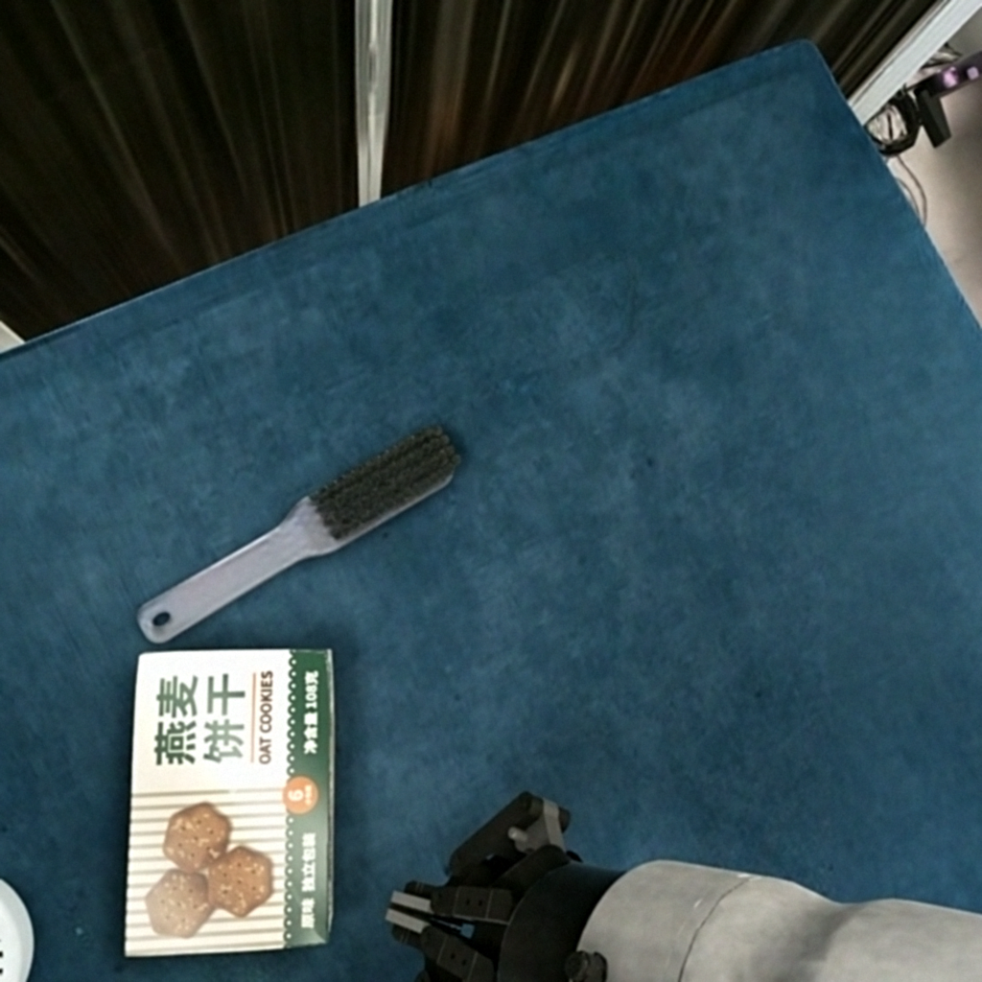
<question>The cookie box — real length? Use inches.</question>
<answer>5.9 inches</answer>
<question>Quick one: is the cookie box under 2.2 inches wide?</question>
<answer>no</answer>
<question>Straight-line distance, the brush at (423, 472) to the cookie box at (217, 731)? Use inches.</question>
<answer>7.2 inches</answer>
